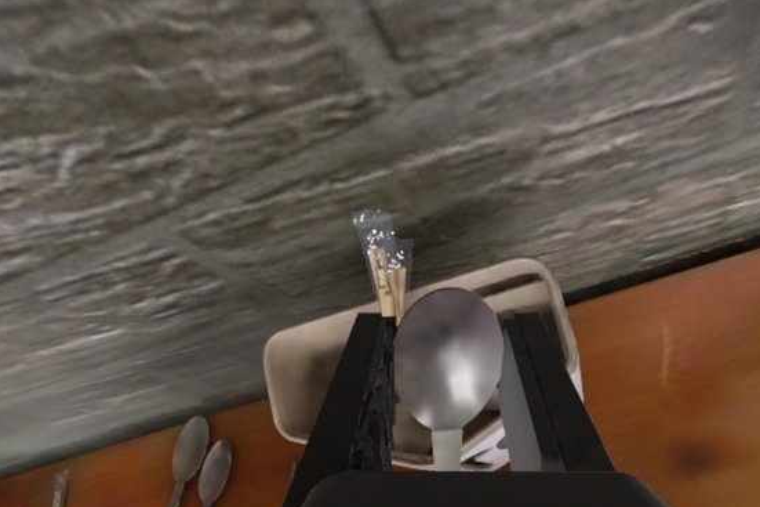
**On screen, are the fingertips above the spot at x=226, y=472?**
Yes

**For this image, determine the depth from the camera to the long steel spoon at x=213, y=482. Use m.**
0.402m

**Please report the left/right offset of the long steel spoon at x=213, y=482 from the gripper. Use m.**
Left: 0.212m

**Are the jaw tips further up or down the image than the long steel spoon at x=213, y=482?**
Up

